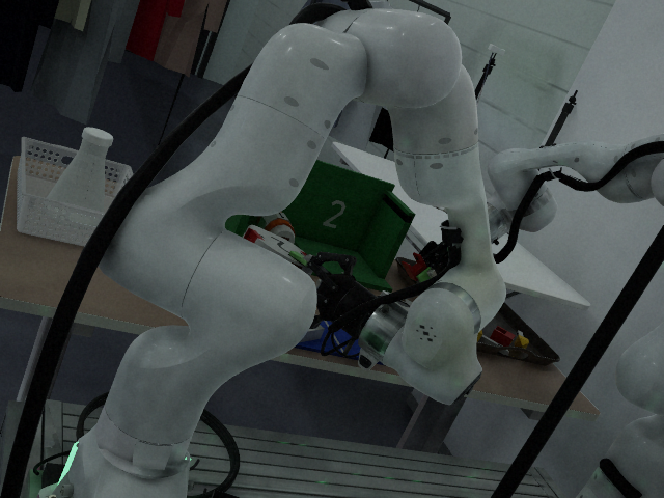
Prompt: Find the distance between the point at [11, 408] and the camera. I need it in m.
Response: 1.11 metres

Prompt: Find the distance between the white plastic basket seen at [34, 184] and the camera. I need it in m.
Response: 1.44 metres

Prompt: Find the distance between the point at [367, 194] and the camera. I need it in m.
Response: 1.77 metres

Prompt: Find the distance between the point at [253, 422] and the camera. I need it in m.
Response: 2.65 metres

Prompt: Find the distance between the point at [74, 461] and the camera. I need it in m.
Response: 0.88 metres

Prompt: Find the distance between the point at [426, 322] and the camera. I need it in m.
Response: 1.04 metres

